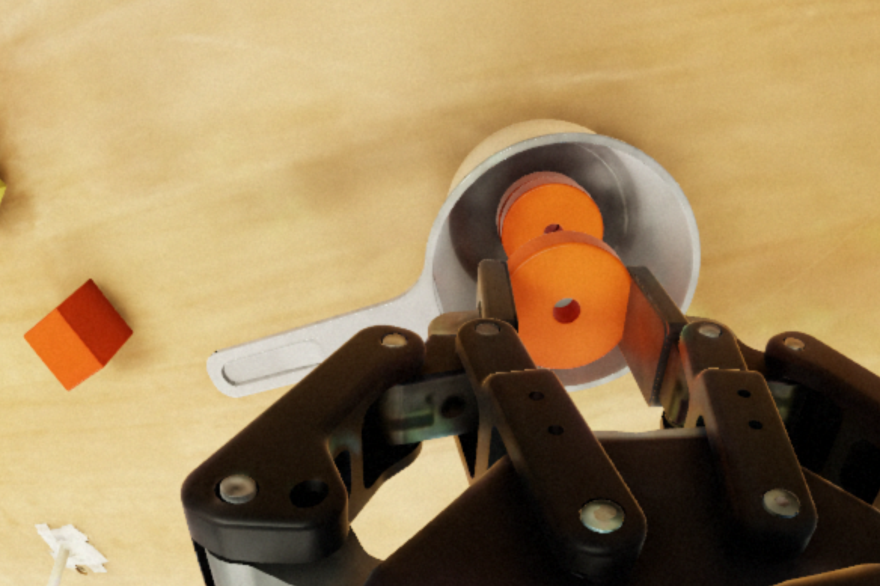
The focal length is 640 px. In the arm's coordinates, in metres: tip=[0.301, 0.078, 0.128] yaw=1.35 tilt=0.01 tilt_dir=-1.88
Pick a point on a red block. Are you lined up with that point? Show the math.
Red block: at (73, 338)
Where the gripper would land: (537, 227)
Gap right in the image ≈ -0.185 m
Gap up in the image ≈ -0.054 m
Image right, in the arm's axes = (cos(yaw), sin(yaw)) = (cos(1.35), sin(1.35)) = (0.219, 0.976)
Image up, in the arm's axes = (-sin(yaw), cos(yaw)) = (-0.976, 0.219)
Move = gap right * image right + gap up * image up = -0.185 * (0.219, 0.976) + (-0.054) * (-0.976, 0.219) = (0.012, -0.192) m
Goal = tip + move = (0.301, 0.078) + (0.012, -0.192) = (0.313, -0.114) m
Distance to move = sqrt(0.012^2 + (-0.192)^2) = 0.192 m
Lined up (within 0.02 m)? 0.192 >= 0.02, so no
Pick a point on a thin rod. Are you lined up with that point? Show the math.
Thin rod: at (68, 555)
Where the gripper would land: (537, 227)
Gap right in the image ≈ -0.257 m
Gap up in the image ≈ -0.234 m
Image right, in the arm's axes = (cos(yaw), sin(yaw)) = (cos(1.35), sin(1.35)) = (0.219, 0.976)
Image up, in the arm's axes = (-sin(yaw), cos(yaw)) = (-0.976, 0.219)
Move = gap right * image right + gap up * image up = -0.257 * (0.219, 0.976) + (-0.234) * (-0.976, 0.219) = (0.172, -0.302) m
Goal = tip + move = (0.301, 0.078) + (0.172, -0.302) = (0.473, -0.224) m
Distance to move = sqrt(0.172^2 + (-0.302)^2) = 0.348 m
Lined up (within 0.02 m)? 0.348 >= 0.02, so no
